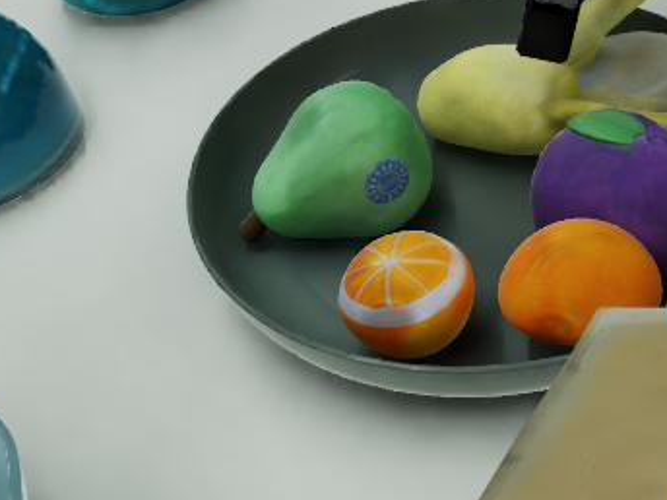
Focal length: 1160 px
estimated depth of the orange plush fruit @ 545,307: 404 millimeters
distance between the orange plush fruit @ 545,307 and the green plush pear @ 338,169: 112 millimeters
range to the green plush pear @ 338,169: 471 millimeters
